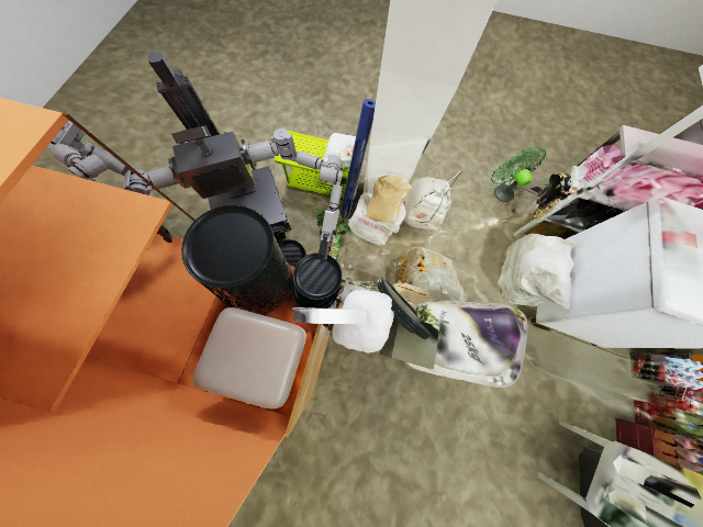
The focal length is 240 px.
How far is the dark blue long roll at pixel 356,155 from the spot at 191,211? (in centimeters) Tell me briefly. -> Somewhere around 165cm.
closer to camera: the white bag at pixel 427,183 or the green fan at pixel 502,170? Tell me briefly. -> The white bag.
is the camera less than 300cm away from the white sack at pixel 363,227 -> Yes
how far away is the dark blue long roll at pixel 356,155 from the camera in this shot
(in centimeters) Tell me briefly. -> About 171cm from the camera.
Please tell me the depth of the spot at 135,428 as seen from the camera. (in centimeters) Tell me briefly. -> Estimated at 76cm.
